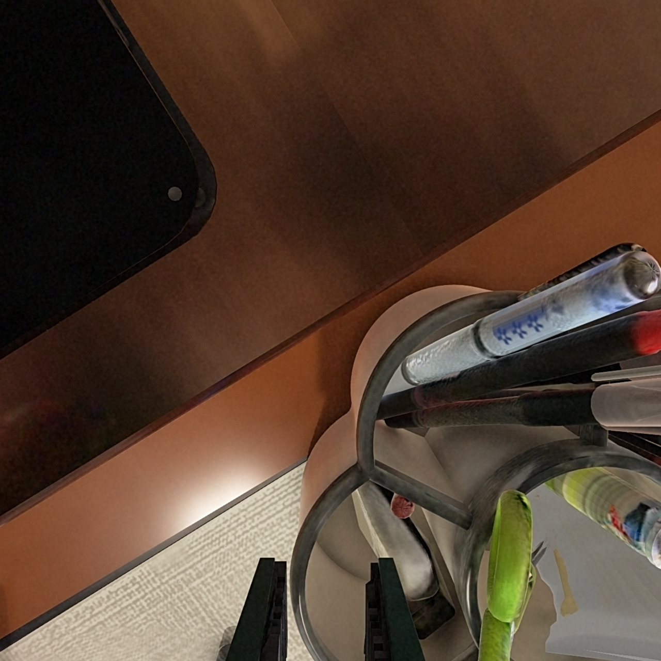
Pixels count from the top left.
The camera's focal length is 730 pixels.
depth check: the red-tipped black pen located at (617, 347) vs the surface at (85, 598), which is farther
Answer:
The surface at (85, 598).
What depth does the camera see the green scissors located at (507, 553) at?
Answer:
6.0 inches.
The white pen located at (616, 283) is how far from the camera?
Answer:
6.2 inches.
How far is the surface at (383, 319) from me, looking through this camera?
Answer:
10.3 inches.
